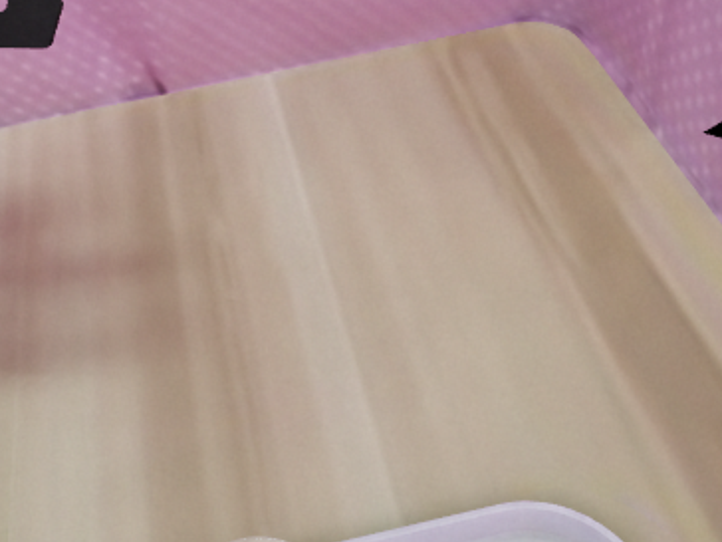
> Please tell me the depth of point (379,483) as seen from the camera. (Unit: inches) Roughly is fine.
I'd estimate 12 in.
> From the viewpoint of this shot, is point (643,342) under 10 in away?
nope
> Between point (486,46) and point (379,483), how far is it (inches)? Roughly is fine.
Just about 11 in.
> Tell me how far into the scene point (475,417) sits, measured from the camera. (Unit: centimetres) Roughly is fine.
Looks like 33 cm.
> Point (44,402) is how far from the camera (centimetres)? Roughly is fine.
Maybe 34 cm.
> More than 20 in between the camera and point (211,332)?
nope
